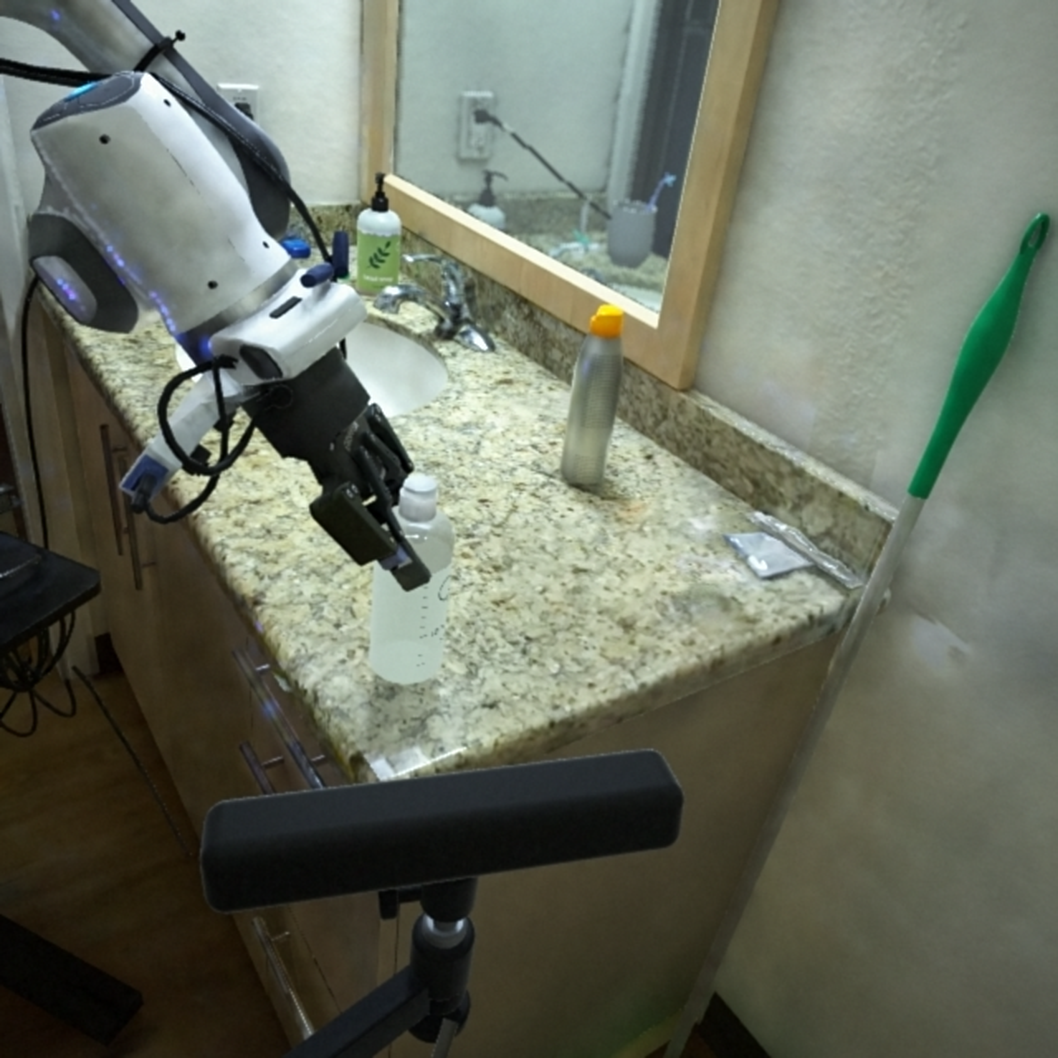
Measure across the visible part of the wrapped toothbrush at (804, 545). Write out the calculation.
True size ≈ 14.4 cm
Endpoints: (753, 510), (861, 585)
Size in the image = sqrt((861 - 753)^2 + (585 - 510)^2) = 131 px
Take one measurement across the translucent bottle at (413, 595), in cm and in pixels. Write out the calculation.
True size ≈ 5.5 cm
Endpoints: (372, 591), (447, 599)
Size in the image = sqrt((447 - 372)^2 + (599 - 591)^2) = 75 px
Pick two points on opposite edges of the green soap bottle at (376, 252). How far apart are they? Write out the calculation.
True size ≈ 6.6 cm
Endpoints: (357, 252), (399, 252)
Size in the image = 399 - 357 = 42 px
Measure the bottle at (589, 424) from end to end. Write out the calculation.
True size ≈ 16.5 cm
Endpoints: (580, 482), (604, 337)
Size in the image = sqrt((604 - 580)^2 + (482 - 337)^2) = 147 px
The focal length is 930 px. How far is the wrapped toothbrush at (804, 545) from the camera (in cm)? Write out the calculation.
Depth = focal length * true size / size in the image = 930 * 14.4 / 131 = 102.2 cm
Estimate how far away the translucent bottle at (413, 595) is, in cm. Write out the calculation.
Depth = focal length * true size / size in the image = 930 * 5.5 / 75 = 68.2 cm
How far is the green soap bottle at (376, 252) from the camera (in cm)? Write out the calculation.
Depth = focal length * true size / size in the image = 930 * 6.6 / 42 = 146.1 cm
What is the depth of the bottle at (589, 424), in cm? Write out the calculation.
Depth = focal length * true size / size in the image = 930 * 16.5 / 147 = 104.4 cm
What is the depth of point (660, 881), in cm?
105.7
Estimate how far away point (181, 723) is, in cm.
136.8
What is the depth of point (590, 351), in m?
0.96
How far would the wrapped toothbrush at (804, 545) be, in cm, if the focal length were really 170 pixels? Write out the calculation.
Depth = focal length * true size / size in the image = 170 * 14.4 / 131 = 18.7 cm
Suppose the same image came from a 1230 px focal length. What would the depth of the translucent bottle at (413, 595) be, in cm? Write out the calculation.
Depth = focal length * true size / size in the image = 1230 * 5.5 / 75 = 90.2 cm
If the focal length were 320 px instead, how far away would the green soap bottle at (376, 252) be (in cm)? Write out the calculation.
Depth = focal length * true size / size in the image = 320 * 6.6 / 42 = 50.3 cm
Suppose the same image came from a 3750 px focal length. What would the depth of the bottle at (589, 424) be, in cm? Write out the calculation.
Depth = focal length * true size / size in the image = 3750 * 16.5 / 147 = 420.9 cm
